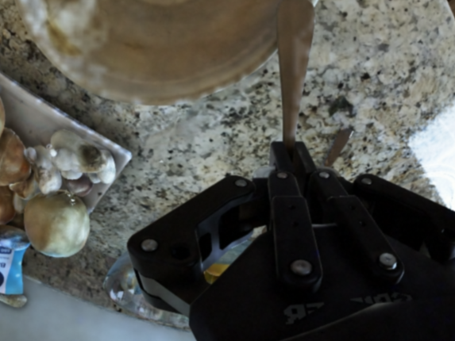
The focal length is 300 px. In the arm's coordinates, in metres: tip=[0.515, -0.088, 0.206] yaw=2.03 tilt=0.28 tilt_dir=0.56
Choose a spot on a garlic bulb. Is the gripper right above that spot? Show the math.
Garlic bulb: at (73, 148)
Going straight down, the gripper lands at: (263, 63)
Error right in the picture ≈ -0.192 m
Error up in the picture ≈ -0.065 m
Picture right, in the arm's axes = (cos(yaw), sin(yaw)) = (cos(2.03), sin(2.03)) = (-0.443, 0.896)
Picture up, in the arm's axes = (-sin(yaw), cos(yaw)) = (-0.896, -0.443)
Move = error right × picture right + error up × picture up = -0.192 × (-0.443, 0.896) + (-0.065) × (-0.896, -0.443) = (0.143, -0.143) m
New position = tip + move = (0.515, -0.088) + (0.143, -0.143) = (0.658, -0.231) m
Length of the move = √(0.143² + (-0.143)²) = 0.202 m
Lined up (within 0.02 m)? 0.202 ≥ 0.02, so no
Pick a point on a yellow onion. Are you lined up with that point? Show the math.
Yellow onion: at (44, 220)
Going straight down, the gripper lands at: (263, 63)
Error right in the picture ≈ -0.248 m
Error up in the picture ≈ -0.139 m
Picture right, in the arm's axes = (cos(yaw), sin(yaw)) = (cos(2.03), sin(2.03)) = (-0.443, 0.896)
Picture up, in the arm's axes = (-sin(yaw), cos(yaw)) = (-0.896, -0.443)
Move = error right × picture right + error up × picture up = -0.248 × (-0.443, 0.896) + (-0.139) × (-0.896, -0.443) = (0.234, -0.161) m
New position = tip + move = (0.515, -0.088) + (0.234, -0.161) = (0.749, -0.249) m
Length of the move = √(0.234² + (-0.161)²) = 0.284 m
Lined up (within 0.02 m)? 0.284 ≥ 0.02, so no
